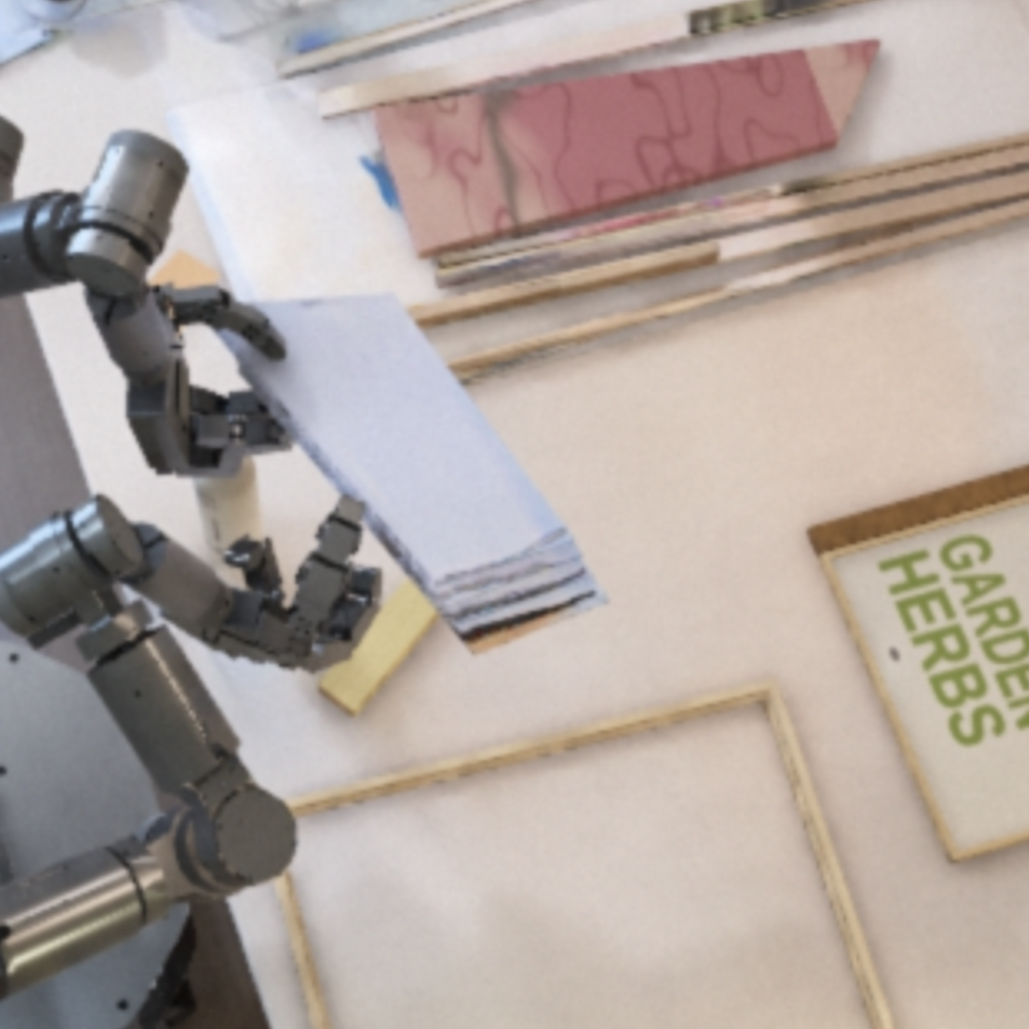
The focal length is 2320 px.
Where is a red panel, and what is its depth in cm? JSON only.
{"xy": [695, 111], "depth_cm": 243.3}
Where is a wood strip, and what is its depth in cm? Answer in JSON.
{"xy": [858, 217], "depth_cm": 241.3}
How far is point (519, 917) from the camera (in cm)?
220.0
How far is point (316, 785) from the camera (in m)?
2.240
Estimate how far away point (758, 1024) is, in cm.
217.0
